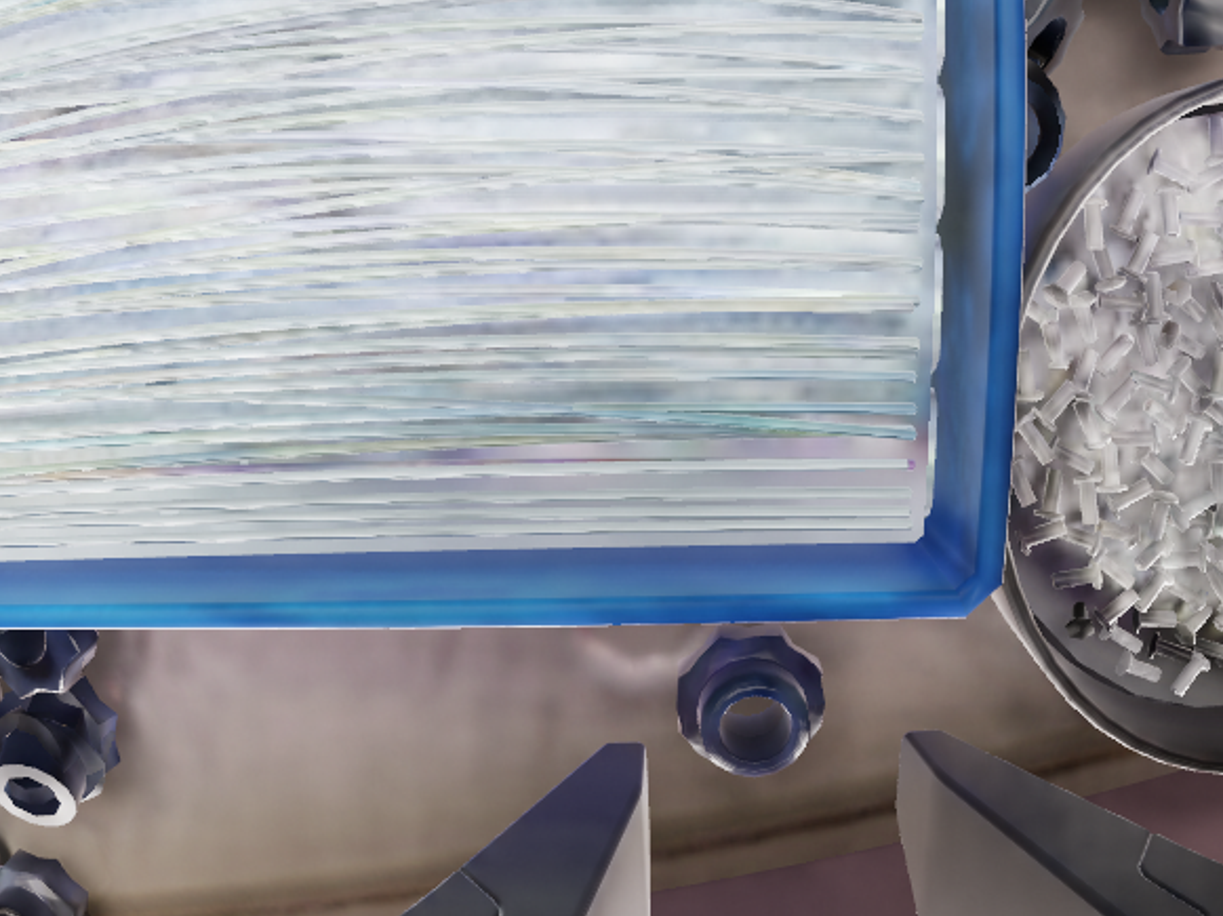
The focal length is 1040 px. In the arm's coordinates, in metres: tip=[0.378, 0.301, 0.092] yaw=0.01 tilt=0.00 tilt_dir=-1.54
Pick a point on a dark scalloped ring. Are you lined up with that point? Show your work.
Dark scalloped ring: at (756, 670)
Going straight down, the gripper lands at: (752, 683)
Gap right in the picture ≈ 0.000 m
Gap up in the picture ≈ 0.006 m
Picture right, in the arm's axes = (cos(yaw), sin(yaw)) = (cos(0.01), sin(0.01)) = (1.000, 0.010)
Picture up, in the arm's axes = (-sin(yaw), cos(yaw)) = (-0.010, 1.000)
Move = gap right × picture right + gap up × picture up = 0.000 × (1.000, 0.010) + 0.006 × (-0.010, 1.000) = (0.000, 0.006) m
New position = tip + move = (0.378, 0.301) + (0.000, 0.006) = (0.378, 0.307) m
Distance to move = √(0.000² + 0.006²) = 0.006 m
Lined up (within 0.02 m)? 0.006 < 0.02, so yes
